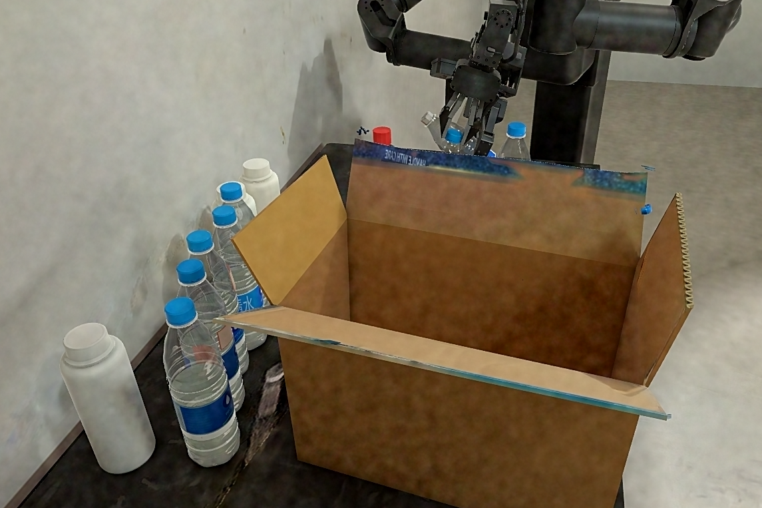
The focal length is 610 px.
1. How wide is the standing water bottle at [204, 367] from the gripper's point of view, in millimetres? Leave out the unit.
62
